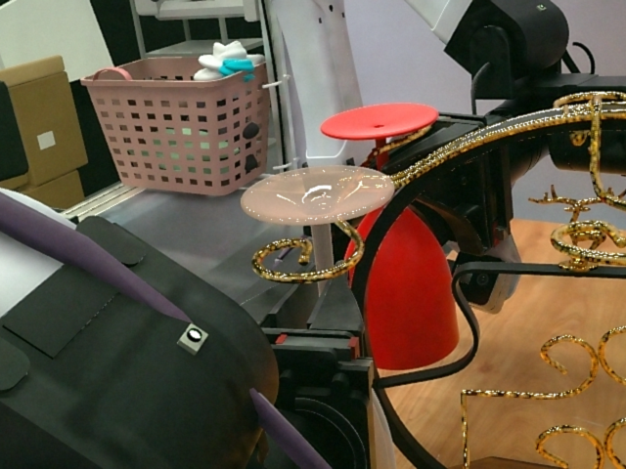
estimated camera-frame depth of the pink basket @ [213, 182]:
113.5 cm
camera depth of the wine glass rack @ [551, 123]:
35.2 cm
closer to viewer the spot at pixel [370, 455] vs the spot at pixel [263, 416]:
the spot at pixel [263, 416]
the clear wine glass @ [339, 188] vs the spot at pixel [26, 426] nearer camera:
the spot at pixel [26, 426]
